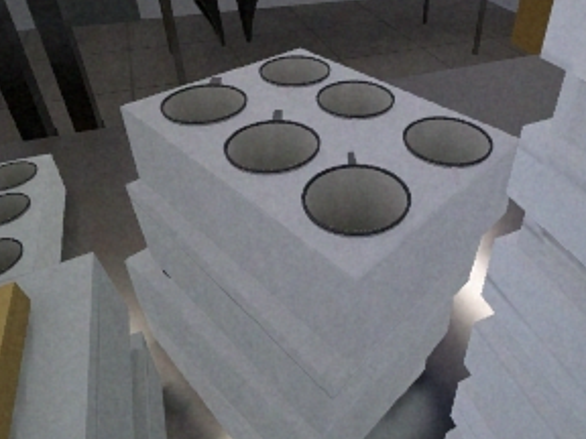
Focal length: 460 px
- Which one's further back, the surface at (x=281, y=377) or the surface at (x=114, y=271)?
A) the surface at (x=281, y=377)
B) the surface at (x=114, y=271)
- B
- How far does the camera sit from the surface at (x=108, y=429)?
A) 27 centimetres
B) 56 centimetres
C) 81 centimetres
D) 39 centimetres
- A
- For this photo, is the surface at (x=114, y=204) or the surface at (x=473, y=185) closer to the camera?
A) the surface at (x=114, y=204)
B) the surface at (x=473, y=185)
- B
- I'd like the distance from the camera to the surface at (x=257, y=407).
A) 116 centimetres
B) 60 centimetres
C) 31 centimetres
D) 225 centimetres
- C
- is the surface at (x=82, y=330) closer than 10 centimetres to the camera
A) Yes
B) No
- B
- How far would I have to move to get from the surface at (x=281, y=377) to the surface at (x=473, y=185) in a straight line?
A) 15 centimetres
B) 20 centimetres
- A
